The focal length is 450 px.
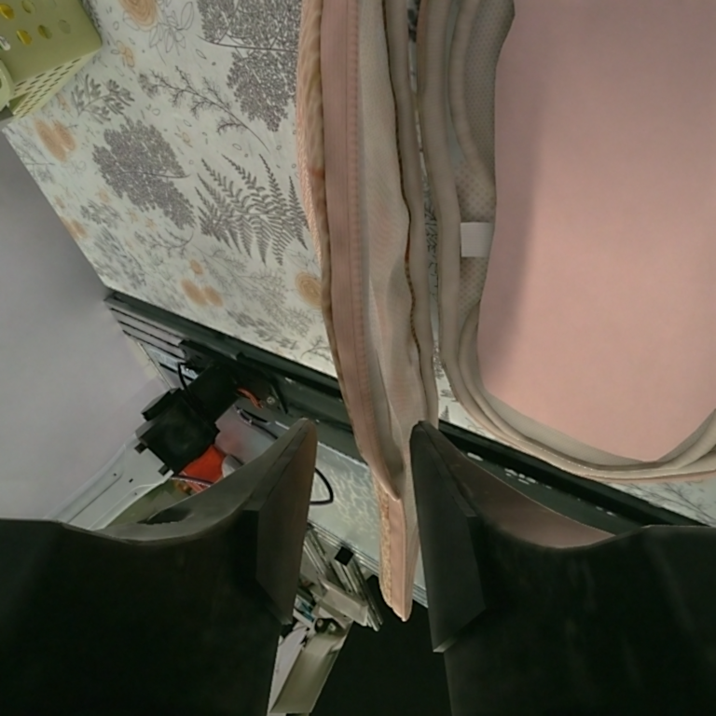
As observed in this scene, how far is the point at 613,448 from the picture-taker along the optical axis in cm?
27.6

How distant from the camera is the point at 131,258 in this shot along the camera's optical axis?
0.58m

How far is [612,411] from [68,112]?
0.54 m

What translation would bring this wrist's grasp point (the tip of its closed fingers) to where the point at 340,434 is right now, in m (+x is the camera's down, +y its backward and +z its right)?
(0.079, -0.421, -0.023)

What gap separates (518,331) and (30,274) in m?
0.73

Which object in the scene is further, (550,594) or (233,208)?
(233,208)

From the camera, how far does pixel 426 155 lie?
8.77 inches

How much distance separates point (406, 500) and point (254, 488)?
0.21 m

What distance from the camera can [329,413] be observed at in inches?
21.60

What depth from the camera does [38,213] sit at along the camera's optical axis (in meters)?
0.66

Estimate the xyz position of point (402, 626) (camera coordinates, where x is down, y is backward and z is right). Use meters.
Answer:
(0.861, -1.433, 0.142)

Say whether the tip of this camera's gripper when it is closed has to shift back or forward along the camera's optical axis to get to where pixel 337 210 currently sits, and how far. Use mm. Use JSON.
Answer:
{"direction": "back", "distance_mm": 69}

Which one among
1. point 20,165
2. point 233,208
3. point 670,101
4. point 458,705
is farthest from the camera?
point 20,165

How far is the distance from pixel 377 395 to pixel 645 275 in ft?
0.57

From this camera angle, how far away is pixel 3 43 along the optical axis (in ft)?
1.25

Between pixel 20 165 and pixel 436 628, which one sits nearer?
pixel 436 628

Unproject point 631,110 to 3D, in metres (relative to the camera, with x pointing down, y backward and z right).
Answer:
(-0.094, -0.169, 0.104)

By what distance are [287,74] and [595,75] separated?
0.588 feet

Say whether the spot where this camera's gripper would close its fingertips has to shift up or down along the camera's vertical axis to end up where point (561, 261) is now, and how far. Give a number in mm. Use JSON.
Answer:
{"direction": "up", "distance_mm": 66}

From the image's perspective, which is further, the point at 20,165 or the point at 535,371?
the point at 20,165

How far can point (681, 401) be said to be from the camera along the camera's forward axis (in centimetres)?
23.6

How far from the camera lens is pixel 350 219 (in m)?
0.07

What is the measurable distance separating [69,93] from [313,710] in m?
1.58

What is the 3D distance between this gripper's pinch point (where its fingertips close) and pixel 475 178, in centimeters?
15.7

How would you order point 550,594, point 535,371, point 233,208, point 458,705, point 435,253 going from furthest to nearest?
point 233,208 > point 435,253 > point 535,371 > point 458,705 > point 550,594

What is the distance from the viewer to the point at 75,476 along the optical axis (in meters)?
0.82

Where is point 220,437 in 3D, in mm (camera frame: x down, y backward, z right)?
(163, -915, -282)
